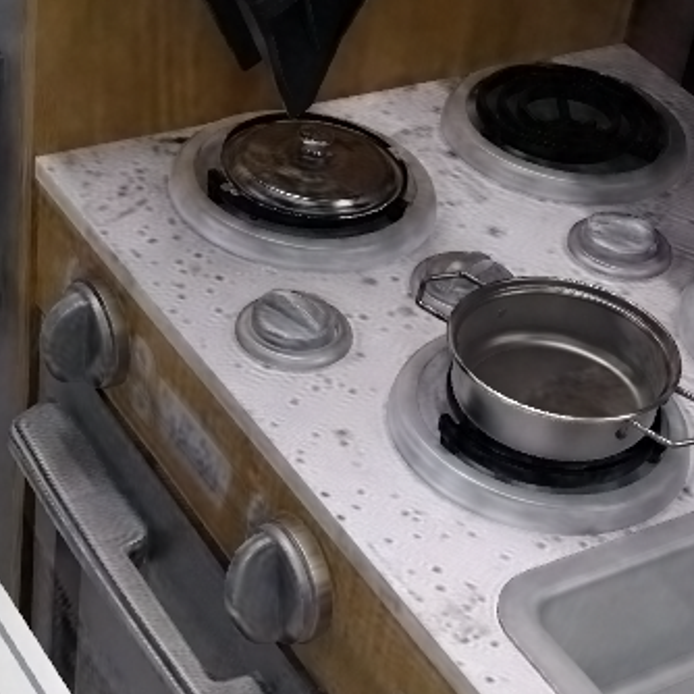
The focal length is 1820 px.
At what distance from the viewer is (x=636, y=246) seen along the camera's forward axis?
904 millimetres

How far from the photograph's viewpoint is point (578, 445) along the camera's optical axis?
0.738 m

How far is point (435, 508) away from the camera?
2.447 ft

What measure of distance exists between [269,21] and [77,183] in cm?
16.0

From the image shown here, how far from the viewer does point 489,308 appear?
31.24 inches

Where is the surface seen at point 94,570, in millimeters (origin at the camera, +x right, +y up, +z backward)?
(-123, -109, -886)

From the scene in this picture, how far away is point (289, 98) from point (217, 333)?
0.112 metres

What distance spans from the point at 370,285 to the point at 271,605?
17.4 cm

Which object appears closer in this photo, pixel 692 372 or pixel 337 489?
pixel 337 489

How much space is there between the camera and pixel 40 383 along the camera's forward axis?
100.6 centimetres

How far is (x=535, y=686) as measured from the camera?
672mm

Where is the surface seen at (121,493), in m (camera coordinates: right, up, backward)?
(-0.114, -0.074, -0.922)

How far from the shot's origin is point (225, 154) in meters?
0.907

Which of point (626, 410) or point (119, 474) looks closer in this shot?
point (626, 410)

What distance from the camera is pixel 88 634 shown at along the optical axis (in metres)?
1.084

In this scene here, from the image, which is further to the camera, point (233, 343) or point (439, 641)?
point (233, 343)

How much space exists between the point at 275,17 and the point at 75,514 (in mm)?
270

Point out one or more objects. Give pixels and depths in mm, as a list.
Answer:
- panel knob (65, 335): 884 mm
- silver metal pot (524, 333): 811 mm
- silver pot lid (348, 167): 898 mm
